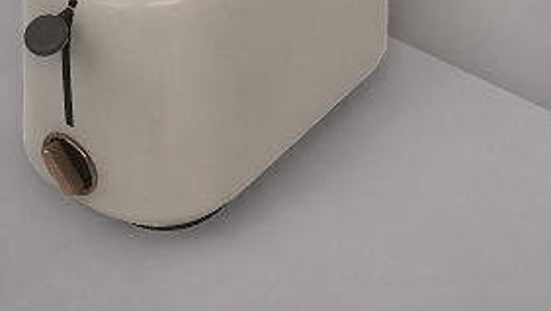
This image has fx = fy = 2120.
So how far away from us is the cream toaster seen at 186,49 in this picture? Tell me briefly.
Looks like 1025 mm.
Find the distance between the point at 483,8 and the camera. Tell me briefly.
Depth: 1152 mm.
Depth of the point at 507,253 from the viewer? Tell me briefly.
1095 mm.
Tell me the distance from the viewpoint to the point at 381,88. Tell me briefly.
The camera is 1184 mm from the point at 381,88.
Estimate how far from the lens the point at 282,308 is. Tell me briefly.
Its depth is about 1075 mm.
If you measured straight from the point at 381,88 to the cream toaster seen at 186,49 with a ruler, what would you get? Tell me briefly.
Estimated: 190 mm.
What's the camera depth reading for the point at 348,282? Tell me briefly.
1085 mm from the camera.
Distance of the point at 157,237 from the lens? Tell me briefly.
I'd say 1111 mm.
